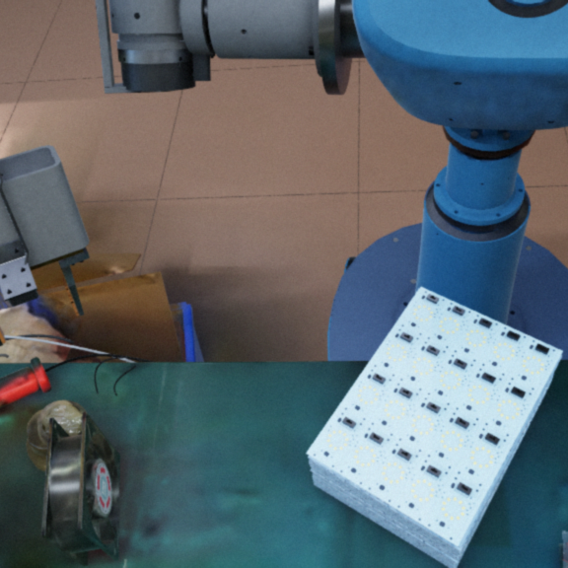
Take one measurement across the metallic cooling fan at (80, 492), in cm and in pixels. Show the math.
Actual size ≈ 16.0 cm
Opposite edges: (80, 564), (82, 415)
Size in pixels = √((82 - 80)² + (564 - 415)²) = 149 px
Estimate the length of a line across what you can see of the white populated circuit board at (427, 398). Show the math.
Actual size ≈ 16.7 cm
Opposite edges: (368, 362), (510, 449)
Size in pixels = √((510 - 368)² + (449 - 362)²) = 167 px
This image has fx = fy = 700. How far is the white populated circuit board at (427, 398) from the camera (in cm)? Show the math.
Distance = focal length × actual size / size in pixels = 700 × 16.7 / 167 = 70.0 cm
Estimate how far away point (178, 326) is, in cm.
150.4
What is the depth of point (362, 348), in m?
1.40
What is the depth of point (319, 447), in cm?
70.6
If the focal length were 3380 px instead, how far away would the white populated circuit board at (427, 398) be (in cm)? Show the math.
Distance = focal length × actual size / size in pixels = 3380 × 16.7 / 167 = 338.0 cm
